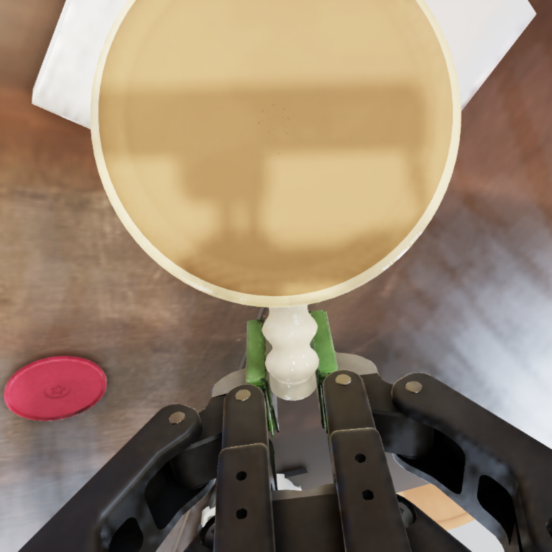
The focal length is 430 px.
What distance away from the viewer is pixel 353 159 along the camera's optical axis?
104 millimetres

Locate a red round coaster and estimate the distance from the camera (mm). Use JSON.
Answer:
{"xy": [39, 398], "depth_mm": 429}

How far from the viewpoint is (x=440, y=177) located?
0.10m

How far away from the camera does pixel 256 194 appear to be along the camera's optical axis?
105 millimetres

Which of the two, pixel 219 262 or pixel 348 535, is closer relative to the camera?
pixel 348 535

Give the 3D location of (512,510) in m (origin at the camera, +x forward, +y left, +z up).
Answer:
(0.106, -0.058, -0.057)

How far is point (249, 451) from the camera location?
0.10 m

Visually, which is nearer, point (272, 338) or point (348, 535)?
point (348, 535)

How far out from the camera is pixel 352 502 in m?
0.09

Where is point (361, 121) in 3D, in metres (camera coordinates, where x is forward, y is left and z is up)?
(0.103, -0.020, 0.037)

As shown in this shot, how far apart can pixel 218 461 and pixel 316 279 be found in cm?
4.9

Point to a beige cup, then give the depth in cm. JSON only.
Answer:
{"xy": [291, 169], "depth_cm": 10.4}

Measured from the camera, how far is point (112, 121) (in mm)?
102

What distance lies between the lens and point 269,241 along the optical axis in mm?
106

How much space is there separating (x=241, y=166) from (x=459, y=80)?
0.33m

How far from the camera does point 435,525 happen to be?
3.55 inches

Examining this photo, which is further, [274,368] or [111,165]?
[274,368]

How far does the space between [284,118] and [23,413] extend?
45.1 centimetres

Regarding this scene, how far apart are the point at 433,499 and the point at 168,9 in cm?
157.0
